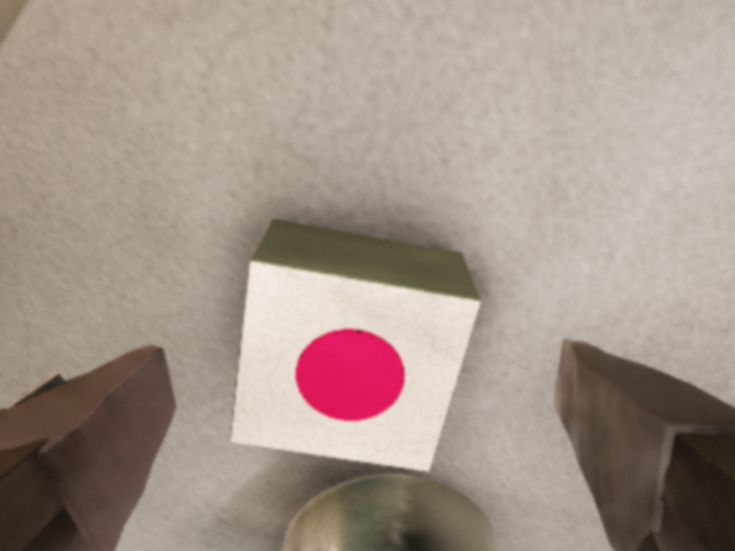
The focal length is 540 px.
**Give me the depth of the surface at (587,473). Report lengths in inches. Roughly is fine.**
Somewhere near 3 inches.

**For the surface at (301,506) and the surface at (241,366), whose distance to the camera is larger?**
Farther: the surface at (301,506)

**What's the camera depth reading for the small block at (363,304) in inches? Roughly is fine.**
About 3 inches from the camera.

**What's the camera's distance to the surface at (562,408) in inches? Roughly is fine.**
The camera is 3 inches from the surface at (562,408).

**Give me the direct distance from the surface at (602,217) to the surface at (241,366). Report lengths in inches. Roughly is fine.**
Somewhere around 3 inches.

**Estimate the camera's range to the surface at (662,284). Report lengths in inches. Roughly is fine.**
Roughly 4 inches.

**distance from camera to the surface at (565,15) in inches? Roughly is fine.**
Somewhere near 3 inches.

